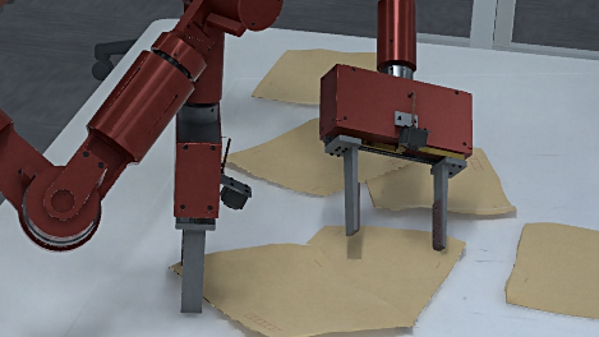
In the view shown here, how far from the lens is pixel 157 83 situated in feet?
6.11

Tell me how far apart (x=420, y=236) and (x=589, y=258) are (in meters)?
0.18

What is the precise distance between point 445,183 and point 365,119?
112 millimetres

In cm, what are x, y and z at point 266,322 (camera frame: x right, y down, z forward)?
(-3.2, 14.7, 196.0)

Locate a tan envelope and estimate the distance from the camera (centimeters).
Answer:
[279, 294], 203.6 centimeters

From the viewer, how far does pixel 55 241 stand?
5.823 ft

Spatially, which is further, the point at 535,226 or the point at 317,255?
the point at 535,226

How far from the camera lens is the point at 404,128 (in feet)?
7.11

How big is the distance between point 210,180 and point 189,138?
0.04m

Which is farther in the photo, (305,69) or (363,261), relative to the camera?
(305,69)

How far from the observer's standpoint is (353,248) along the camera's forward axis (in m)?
2.18

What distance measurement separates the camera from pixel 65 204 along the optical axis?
1754 millimetres

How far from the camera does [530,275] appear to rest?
2137 millimetres

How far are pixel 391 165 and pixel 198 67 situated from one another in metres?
0.59

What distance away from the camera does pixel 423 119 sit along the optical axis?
220.1 cm

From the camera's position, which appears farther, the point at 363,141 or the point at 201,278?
the point at 363,141

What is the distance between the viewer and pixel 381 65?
88.03 inches

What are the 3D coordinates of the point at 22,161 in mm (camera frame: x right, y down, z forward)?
(-245, -6, 1812)
